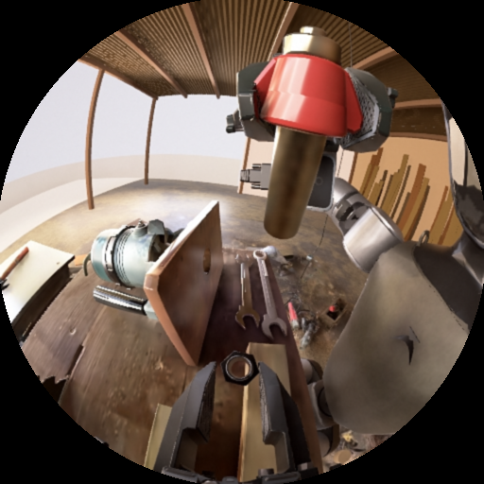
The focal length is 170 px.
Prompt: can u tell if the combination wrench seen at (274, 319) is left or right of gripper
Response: Hmm, right.

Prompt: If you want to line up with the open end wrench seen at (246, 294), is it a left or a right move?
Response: That's right.

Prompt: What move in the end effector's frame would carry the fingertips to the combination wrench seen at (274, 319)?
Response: Move 62 millimetres right, 97 millimetres down and 191 millimetres forward.

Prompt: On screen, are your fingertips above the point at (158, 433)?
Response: Yep.

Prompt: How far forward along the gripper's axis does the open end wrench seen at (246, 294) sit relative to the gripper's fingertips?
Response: 245 millimetres forward.

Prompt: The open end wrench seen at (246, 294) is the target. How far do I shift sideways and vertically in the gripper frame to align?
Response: Move 10 millimetres right and 69 millimetres down.

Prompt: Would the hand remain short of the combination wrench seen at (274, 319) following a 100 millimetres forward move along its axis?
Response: Yep.

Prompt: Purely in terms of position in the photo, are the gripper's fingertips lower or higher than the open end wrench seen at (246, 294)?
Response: In the photo, the gripper's fingertips appear lower than the open end wrench seen at (246, 294).

